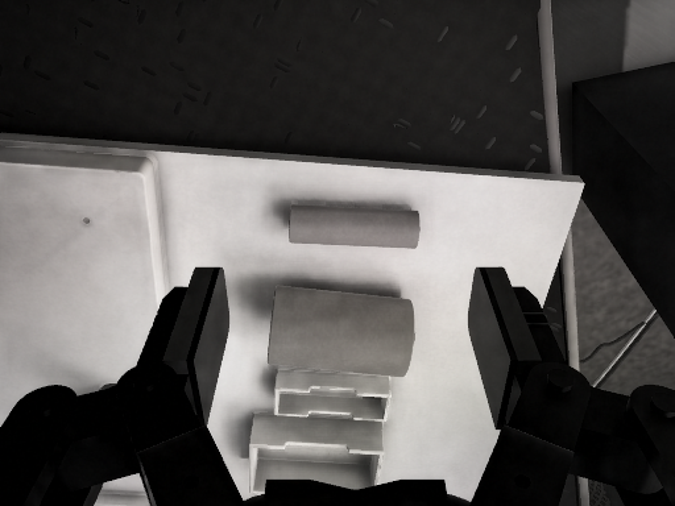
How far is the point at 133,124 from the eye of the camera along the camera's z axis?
0.234 meters

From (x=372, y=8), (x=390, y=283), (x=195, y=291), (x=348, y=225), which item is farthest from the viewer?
(x=390, y=283)

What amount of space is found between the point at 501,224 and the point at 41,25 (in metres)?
0.186

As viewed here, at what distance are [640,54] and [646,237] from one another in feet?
0.842

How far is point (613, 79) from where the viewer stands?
2.322 feet

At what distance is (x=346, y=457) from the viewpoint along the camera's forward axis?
0.332 m

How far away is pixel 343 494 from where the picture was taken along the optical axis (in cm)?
10.4

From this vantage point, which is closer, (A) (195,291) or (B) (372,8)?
(A) (195,291)

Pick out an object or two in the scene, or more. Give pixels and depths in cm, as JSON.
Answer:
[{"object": "thin grey rod", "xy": [388, 225], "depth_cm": 23.4}, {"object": "thick grey cylinder", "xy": [310, 322], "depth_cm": 24.3}]

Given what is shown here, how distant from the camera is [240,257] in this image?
0.259 m

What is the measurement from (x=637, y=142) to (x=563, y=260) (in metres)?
0.376

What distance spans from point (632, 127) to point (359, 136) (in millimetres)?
473

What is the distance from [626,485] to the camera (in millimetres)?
124

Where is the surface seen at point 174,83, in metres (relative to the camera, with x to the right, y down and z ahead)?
(-0.060, -0.062, 0.225)

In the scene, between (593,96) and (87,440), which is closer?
(87,440)

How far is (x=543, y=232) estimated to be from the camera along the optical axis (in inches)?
9.90

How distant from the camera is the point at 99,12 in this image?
0.211 metres

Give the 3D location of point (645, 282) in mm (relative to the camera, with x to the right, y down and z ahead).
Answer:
(304, 29, 605)
